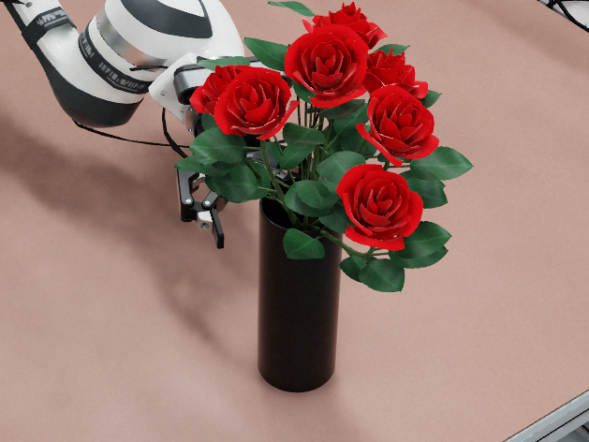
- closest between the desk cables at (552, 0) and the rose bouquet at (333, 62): The rose bouquet
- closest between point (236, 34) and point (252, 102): Point (252, 102)
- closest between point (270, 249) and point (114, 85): Point (270, 249)
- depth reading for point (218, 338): 1.6 metres
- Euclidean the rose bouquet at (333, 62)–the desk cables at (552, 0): 0.9 metres
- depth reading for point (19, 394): 1.5 metres
